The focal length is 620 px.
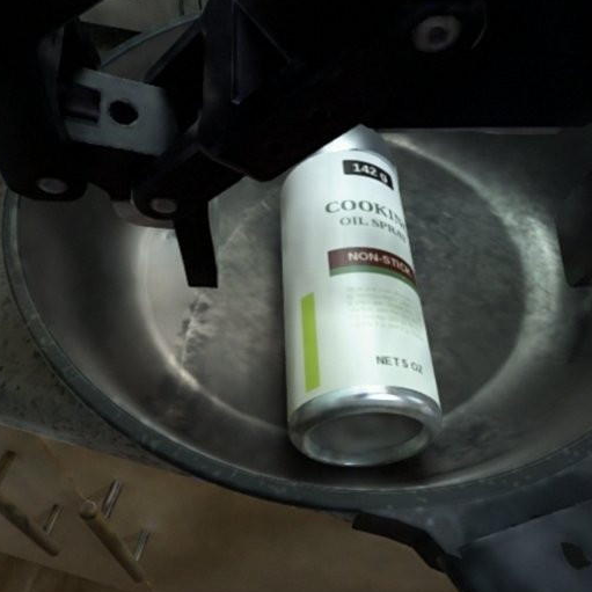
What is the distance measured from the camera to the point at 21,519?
463 mm

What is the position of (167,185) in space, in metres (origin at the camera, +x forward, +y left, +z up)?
(0.105, 0.022, 0.018)

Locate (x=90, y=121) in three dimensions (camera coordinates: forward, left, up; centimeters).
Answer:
(10.8, 3.5, 3.0)

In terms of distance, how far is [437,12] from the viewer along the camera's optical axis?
0.225 ft

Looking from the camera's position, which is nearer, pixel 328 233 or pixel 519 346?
pixel 328 233

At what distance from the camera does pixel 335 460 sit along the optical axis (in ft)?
0.748

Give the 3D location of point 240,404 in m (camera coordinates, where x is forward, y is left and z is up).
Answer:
(0.252, 0.023, -0.045)

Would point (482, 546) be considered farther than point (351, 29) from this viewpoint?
Yes

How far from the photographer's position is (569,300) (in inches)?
11.13

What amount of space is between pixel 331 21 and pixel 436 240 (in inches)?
9.47

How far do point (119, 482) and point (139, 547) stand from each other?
12.8 cm

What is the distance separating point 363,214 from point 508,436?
0.101 m

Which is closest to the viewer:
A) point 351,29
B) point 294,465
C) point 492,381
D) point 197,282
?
point 351,29

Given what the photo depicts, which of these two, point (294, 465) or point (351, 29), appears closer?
point (351, 29)

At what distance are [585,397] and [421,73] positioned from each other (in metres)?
0.190

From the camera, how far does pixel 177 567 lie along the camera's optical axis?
24.73 inches

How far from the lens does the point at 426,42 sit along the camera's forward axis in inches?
2.86

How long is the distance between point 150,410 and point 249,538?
0.265 m

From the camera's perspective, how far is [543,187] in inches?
12.47

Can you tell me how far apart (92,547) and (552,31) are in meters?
0.715

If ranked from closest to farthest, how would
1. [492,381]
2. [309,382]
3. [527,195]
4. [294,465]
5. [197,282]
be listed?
[197,282] < [309,382] < [294,465] < [492,381] < [527,195]

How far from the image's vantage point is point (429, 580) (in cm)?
42.3

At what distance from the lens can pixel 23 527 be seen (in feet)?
1.552
